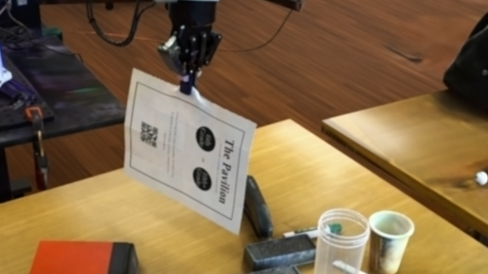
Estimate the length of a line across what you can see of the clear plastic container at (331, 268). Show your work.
True size ~ 6.9 cm
Edges: (314, 269), (359, 273)
Apparent size = sqrt((359 - 314)**2 + (273 - 269)**2) = 45 px
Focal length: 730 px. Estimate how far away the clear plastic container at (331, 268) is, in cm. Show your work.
Depth = focal length * true size / apparent size = 730 * 6.9 / 45 = 111.9 cm
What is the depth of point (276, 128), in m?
1.756
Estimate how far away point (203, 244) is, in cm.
134.7
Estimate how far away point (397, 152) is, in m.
1.676
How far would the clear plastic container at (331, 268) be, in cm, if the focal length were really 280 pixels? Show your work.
Depth = focal length * true size / apparent size = 280 * 6.9 / 45 = 42.9 cm
